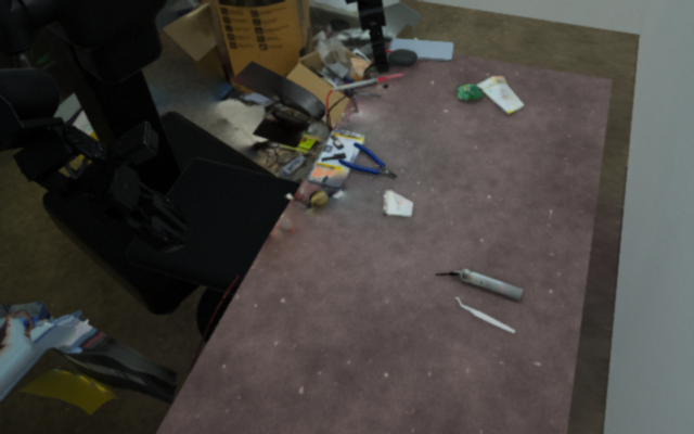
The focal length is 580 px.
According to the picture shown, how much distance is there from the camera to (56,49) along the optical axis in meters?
1.495

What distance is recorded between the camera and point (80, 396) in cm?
138.3

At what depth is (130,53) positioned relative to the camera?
1349 mm

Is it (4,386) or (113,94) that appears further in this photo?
(113,94)

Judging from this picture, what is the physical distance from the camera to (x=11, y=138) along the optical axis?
0.760 m

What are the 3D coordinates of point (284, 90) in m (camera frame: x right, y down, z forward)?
(-0.160, -0.324, 1.492)

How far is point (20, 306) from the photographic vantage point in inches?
44.08

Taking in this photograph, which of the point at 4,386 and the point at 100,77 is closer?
the point at 4,386

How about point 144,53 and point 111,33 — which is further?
point 144,53

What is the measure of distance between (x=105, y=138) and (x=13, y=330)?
0.781 meters

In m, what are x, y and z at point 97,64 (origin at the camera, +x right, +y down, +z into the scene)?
(-0.567, -0.346, 1.323)

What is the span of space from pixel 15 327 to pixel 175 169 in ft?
2.851

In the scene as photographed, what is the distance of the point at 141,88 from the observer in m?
1.615

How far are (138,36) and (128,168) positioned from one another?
559 millimetres

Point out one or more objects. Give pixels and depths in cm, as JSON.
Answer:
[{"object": "yellow angular sheet", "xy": [86, 388], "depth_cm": 135.4}, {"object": "white trapezoidal block", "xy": [400, 206], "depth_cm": 114.7}, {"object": "white battery", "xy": [500, 91], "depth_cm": 134.5}]

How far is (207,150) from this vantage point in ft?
6.607

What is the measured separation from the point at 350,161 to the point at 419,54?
1.331 ft

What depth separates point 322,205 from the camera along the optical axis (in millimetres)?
1156
